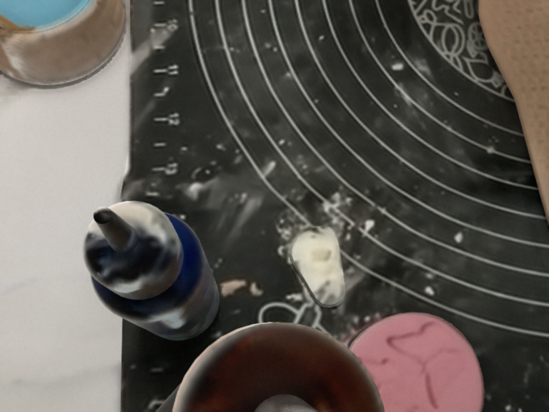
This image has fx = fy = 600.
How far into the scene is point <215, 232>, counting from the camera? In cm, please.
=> 25.6 cm
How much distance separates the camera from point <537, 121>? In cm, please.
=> 27.3 cm
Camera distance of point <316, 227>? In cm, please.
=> 25.5 cm
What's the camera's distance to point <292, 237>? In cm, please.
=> 25.6 cm
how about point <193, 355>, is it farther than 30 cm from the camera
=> Nope
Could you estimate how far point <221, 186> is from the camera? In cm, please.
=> 26.2 cm
